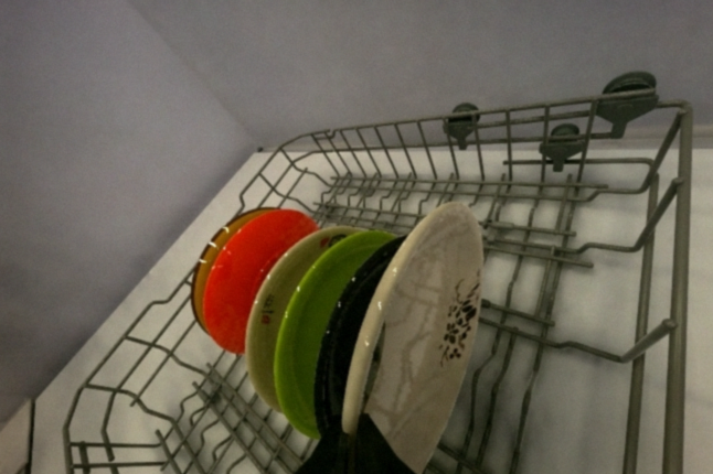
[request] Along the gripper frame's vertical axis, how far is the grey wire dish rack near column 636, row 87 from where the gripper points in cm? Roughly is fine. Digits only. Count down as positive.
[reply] -12
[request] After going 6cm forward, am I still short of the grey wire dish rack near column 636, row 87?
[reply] yes
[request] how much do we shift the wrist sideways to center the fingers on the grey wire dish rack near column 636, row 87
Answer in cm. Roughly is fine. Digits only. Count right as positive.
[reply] 21
